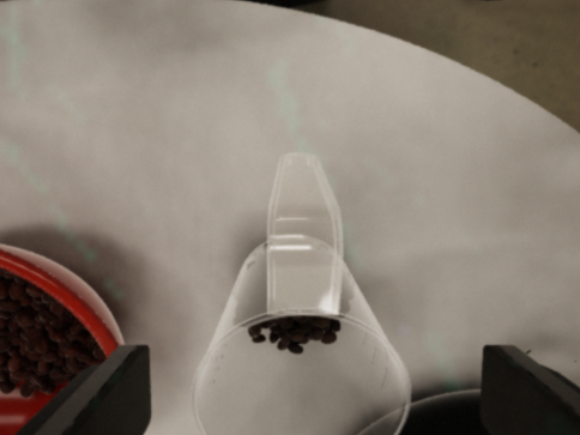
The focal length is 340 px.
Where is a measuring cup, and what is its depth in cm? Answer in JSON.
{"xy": [267, 414], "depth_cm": 15.8}
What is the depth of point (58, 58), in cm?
17.0
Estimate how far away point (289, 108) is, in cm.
17.8
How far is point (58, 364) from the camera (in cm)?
20.4
